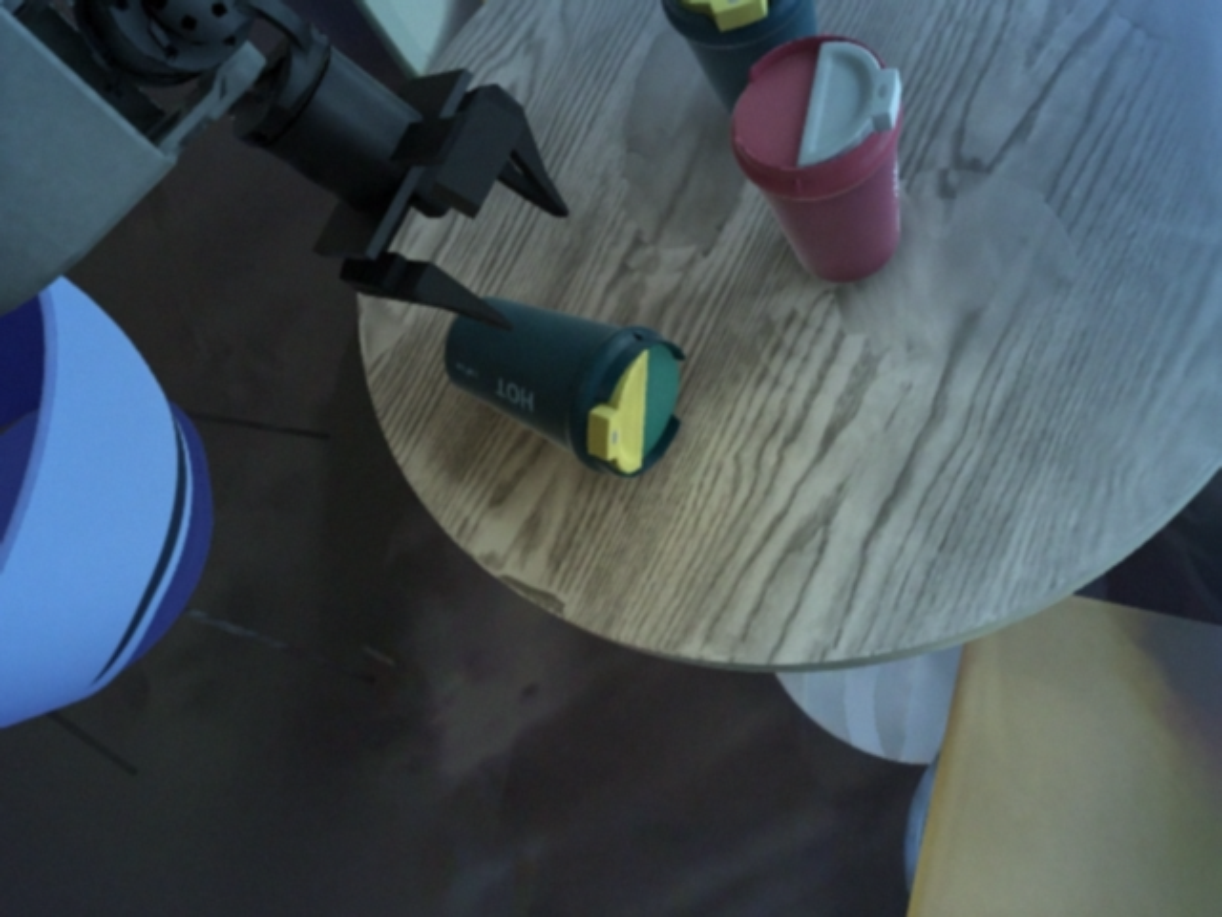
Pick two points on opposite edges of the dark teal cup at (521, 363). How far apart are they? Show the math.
Physical size ≈ 6.8 cm
Edges: (502, 414), (544, 307)
Apparent size = √((544 − 502)² + (414 − 307)²) = 115 px
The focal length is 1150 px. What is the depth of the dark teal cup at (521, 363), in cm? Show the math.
Depth = focal length × physical size ÷ apparent size = 1150 × 6.8 ÷ 115 = 68.0 cm
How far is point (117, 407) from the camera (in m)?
1.349
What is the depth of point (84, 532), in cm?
131.4
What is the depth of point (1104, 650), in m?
0.849
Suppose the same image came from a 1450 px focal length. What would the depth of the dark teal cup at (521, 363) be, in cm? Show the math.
Depth = focal length × physical size ÷ apparent size = 1450 × 6.8 ÷ 115 = 85.7 cm
